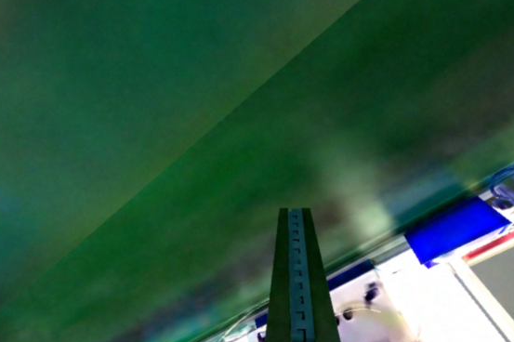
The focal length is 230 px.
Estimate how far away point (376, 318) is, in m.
0.445
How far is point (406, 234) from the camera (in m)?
0.448
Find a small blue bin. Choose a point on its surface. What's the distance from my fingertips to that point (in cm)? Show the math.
Where the fingertips would meet: at (294, 231), depth ≈ 9.7 cm
Small blue bin: at (463, 229), depth ≈ 40.3 cm
Forward = object depth - fingertip depth = 40.3 - 9.7 = 30.6 cm
Right of the fingertips ≈ 31.1 cm
Down from the fingertips ≈ 6.2 cm
Total distance = √(forward² + right² + down²) = √(30.6² + 31.1² + 6.2²) = 44.1 cm
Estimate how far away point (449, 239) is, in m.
0.407
